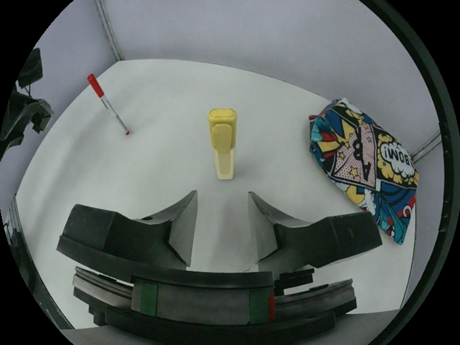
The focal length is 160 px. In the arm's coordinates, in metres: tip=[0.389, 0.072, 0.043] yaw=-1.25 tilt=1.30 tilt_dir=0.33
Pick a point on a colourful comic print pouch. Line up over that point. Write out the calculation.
Colourful comic print pouch: pixel (360, 150)
Spot straight below the gripper: (224, 207)
Error right in the picture ≈ 0.230 m
Error up in the picture ≈ 0.077 m
Picture right, in the arm's axes = (cos(yaw), sin(yaw)) = (cos(-1.25), sin(-1.25)) = (0.315, -0.949)
Picture up, in the arm's axes = (-sin(yaw), cos(yaw)) = (0.949, 0.315)
Move = error right * picture right + error up * picture up = 0.230 * (0.315, -0.949) + 0.077 * (0.949, 0.315) = (0.146, -0.194) m
New position = tip + move = (0.389, 0.072) + (0.146, -0.194) = (0.535, -0.122) m
Length of the move = sqrt(0.146^2 + (-0.194)^2) = 0.243 m
Lined up already (within 0.02 m)? 0.243 >= 0.02, so no
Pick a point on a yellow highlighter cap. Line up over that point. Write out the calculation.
Yellow highlighter cap: pixel (226, 119)
Spot straight below the gripper: (224, 207)
Error right in the picture ≈ 0.004 m
Error up in the picture ≈ 0.040 m
Picture right, in the arm's axes = (cos(yaw), sin(yaw)) = (cos(-1.25), sin(-1.25)) = (0.315, -0.949)
Picture up, in the arm's axes = (-sin(yaw), cos(yaw)) = (0.949, 0.315)
Move = error right * picture right + error up * picture up = 0.004 * (0.315, -0.949) + 0.040 * (0.949, 0.315) = (0.039, 0.009) m
New position = tip + move = (0.389, 0.072) + (0.039, 0.009) = (0.428, 0.081) m
Length of the move = sqrt(0.039^2 + 0.009^2) = 0.040 m
Lined up already (within 0.02 m)? 0.040 >= 0.02, so no
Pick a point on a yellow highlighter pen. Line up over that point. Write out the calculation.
Yellow highlighter pen: pixel (220, 159)
Spot straight below the gripper: (224, 207)
Error right in the picture ≈ -0.004 m
Error up in the picture ≈ 0.039 m
Picture right, in the arm's axes = (cos(yaw), sin(yaw)) = (cos(-1.25), sin(-1.25)) = (0.315, -0.949)
Picture up, in the arm's axes = (-sin(yaw), cos(yaw)) = (0.949, 0.315)
Move = error right * picture right + error up * picture up = -0.004 * (0.315, -0.949) + 0.039 * (0.949, 0.315) = (0.036, 0.016) m
New position = tip + move = (0.389, 0.072) + (0.036, 0.016) = (0.425, 0.088) m
Length of the move = sqrt(0.036^2 + 0.016^2) = 0.039 m
Lined up already (within 0.02 m)? 0.039 >= 0.02, so no
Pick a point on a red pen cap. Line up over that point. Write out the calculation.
Red pen cap: pixel (91, 78)
Spot straight below the gripper: (224, 207)
Error right in the picture ≈ -0.188 m
Error up in the picture ≈ 0.129 m
Picture right, in the arm's axes = (cos(yaw), sin(yaw)) = (cos(-1.25), sin(-1.25)) = (0.315, -0.949)
Picture up, in the arm's axes = (-sin(yaw), cos(yaw)) = (0.949, 0.315)
Move = error right * picture right + error up * picture up = -0.188 * (0.315, -0.949) + 0.129 * (0.949, 0.315) = (0.063, 0.219) m
New position = tip + move = (0.389, 0.072) + (0.063, 0.219) = (0.452, 0.291) m
Length of the move = sqrt(0.063^2 + 0.219^2) = 0.228 m
Lined up already (within 0.02 m)? 0.228 >= 0.02, so no
